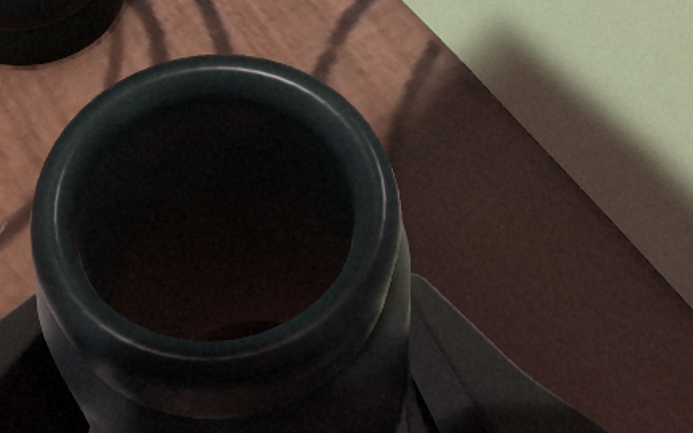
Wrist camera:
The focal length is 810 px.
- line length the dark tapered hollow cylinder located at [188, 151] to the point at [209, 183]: 0.010 m.
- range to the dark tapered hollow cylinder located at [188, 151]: 0.082 m.
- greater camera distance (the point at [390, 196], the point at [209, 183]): The point at [209, 183].
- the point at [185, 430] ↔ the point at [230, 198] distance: 0.035 m.
